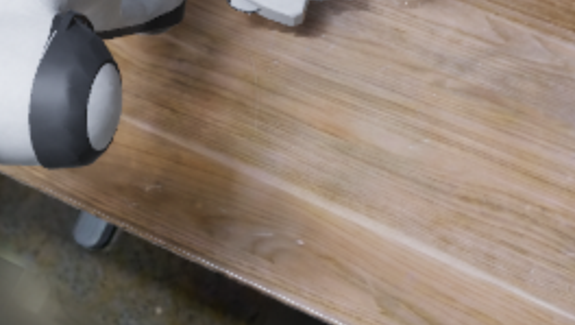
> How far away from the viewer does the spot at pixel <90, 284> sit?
2.26m
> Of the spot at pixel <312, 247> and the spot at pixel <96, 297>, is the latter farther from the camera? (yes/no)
yes
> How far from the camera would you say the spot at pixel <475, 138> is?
1.34m
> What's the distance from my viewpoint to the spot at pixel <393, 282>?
1.30m
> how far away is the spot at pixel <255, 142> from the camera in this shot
1.37m
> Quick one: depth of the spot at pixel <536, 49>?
1.36m
